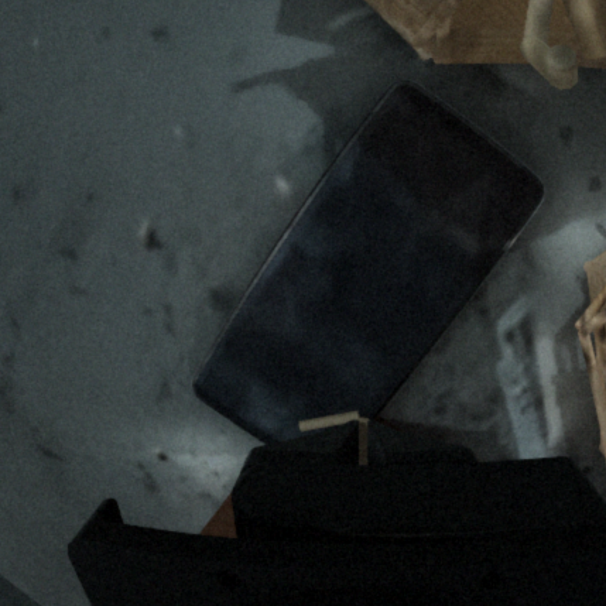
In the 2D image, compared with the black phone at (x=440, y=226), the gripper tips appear lower.
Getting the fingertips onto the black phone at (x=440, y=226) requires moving 3.1 cm to the right, 7.5 cm up and 3.2 cm forward.
